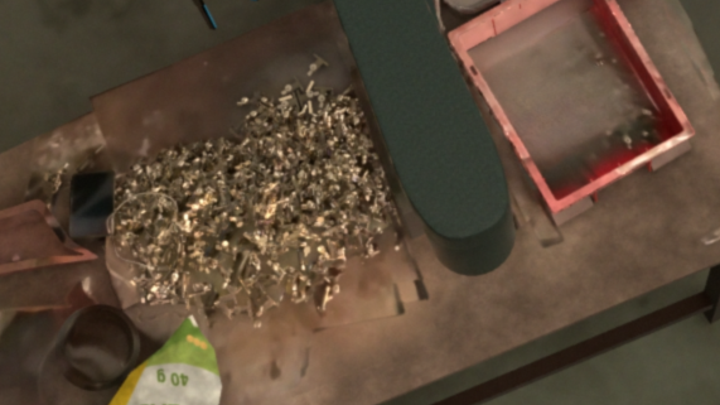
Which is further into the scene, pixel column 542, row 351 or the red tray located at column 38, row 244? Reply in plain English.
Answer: It would be pixel column 542, row 351.
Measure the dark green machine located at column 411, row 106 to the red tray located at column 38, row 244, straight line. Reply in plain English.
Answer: roughly 1.1 m
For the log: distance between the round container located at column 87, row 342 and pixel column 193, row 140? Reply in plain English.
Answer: I get 0.4 m.
